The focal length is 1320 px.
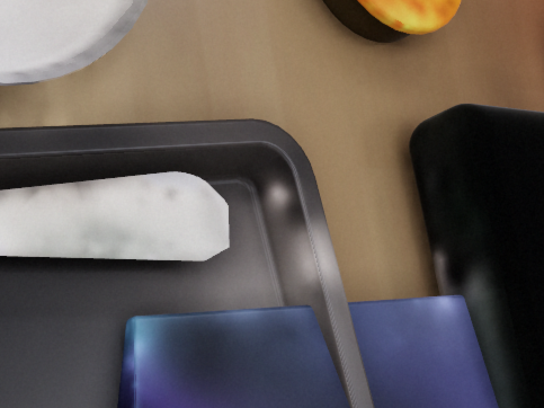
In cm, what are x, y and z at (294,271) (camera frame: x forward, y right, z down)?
(52.3, 0.9, 2.7)

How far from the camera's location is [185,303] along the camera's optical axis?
49.6cm

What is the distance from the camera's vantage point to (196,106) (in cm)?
53.2

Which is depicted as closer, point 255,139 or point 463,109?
point 255,139

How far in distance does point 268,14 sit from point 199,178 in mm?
112

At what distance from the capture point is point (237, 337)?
493mm

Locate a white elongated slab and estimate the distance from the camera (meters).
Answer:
(100, 212), 0.457 meters

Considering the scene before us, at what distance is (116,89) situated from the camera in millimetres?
509

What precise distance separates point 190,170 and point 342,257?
86 mm

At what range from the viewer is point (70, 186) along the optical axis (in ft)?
1.49

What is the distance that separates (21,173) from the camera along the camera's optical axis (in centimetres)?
45.5

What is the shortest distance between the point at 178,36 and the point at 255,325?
0.12 m

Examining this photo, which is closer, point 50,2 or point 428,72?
point 50,2

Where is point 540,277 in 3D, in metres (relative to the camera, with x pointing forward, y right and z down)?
(0.564, 0.114, 0.031)

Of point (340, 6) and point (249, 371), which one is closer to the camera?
point (249, 371)

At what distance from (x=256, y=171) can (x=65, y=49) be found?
4.25 inches

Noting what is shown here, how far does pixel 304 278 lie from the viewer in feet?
1.71

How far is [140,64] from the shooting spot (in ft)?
1.71
